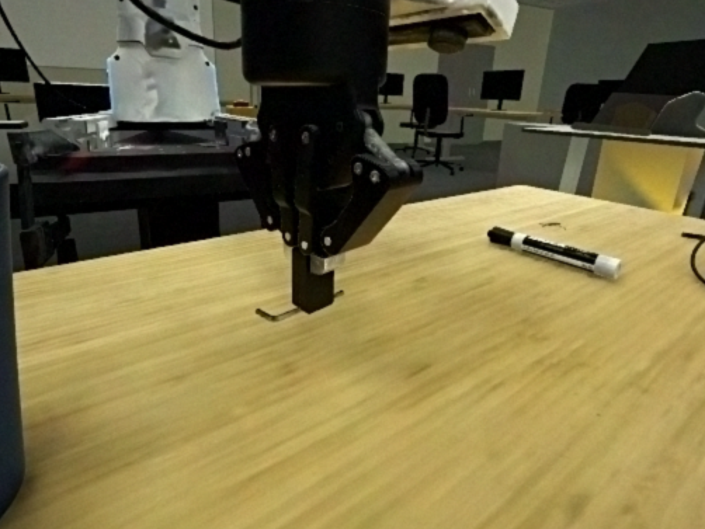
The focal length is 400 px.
**What's the 3D distance the black marker at [549, 250] to the point at [240, 288]? A rough figure will do.**
29 centimeters

**What's the 3D distance the point at [166, 355] to the point at [430, 233]? A rough figure will do.**
31 centimeters

**What's the 3D distance the point at [367, 59] to the point at [430, 24]? A rough figure will do.**
7 centimeters

**What's the 3D distance the point at [579, 306] to the point at [79, 389]? A rough figure will do.**
33 centimeters

**I'd like the distance from the camera to the black marker at [549, 250]. A rough figure will do.**
39 centimeters

**which one closer to camera, the point at [240, 288] or the point at [430, 233]?**
The point at [240, 288]

**What's the camera's distance to the point at [579, 306]? A rough figure will do.**
31 centimeters

